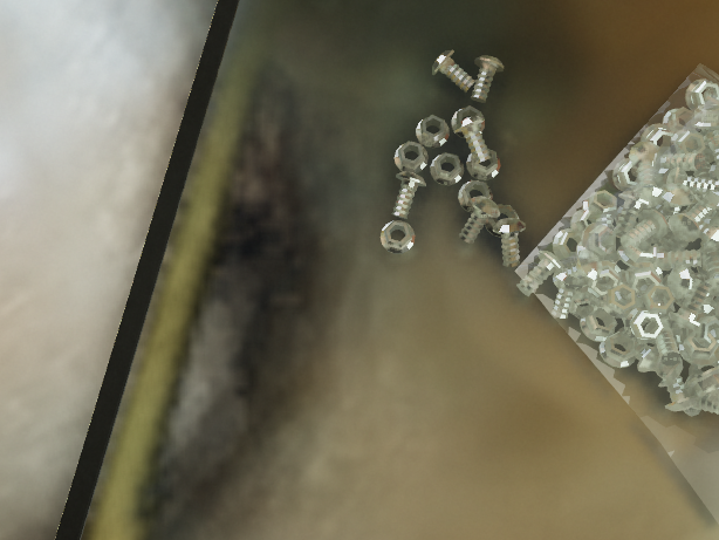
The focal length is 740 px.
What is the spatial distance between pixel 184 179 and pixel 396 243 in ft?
0.226

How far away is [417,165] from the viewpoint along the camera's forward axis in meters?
0.245

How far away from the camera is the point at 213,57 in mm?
234

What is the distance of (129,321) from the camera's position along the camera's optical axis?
0.215 meters

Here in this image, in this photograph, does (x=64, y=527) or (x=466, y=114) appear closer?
(x=64, y=527)

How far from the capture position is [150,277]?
0.218 meters

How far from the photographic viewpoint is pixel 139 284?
0.713 ft

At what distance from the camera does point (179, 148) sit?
0.745 feet

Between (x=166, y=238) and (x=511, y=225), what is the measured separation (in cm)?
10.5

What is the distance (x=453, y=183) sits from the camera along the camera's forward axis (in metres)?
0.245

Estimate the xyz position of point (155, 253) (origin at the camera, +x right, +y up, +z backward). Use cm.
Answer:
(-6.1, 0.5, -22.0)

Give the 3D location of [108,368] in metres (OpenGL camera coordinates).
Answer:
(-0.072, -0.028, -0.212)

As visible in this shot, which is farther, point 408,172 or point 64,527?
point 408,172

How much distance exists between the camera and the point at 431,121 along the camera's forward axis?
0.248m

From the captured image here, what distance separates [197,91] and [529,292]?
122 millimetres

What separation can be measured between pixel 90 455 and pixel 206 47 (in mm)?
129
